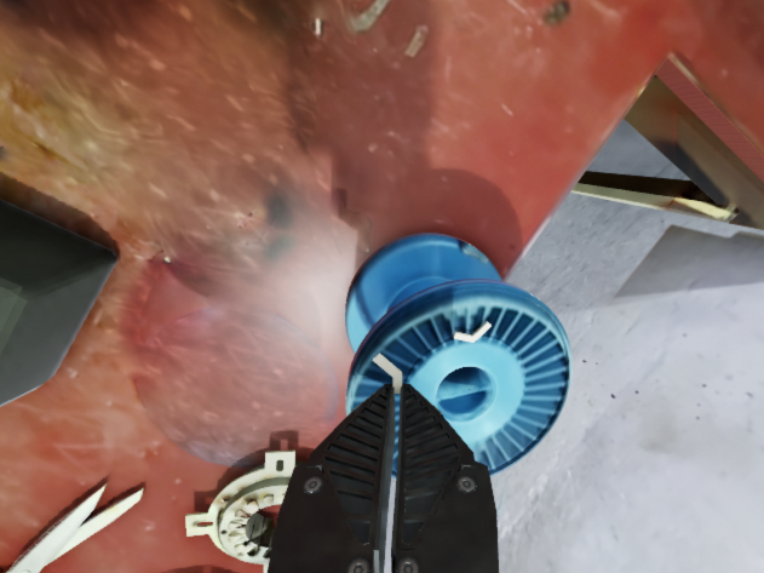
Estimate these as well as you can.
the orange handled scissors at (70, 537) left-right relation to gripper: left
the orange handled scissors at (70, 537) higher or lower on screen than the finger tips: lower
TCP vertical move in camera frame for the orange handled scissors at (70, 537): down
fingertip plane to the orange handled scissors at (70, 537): 7.4 cm
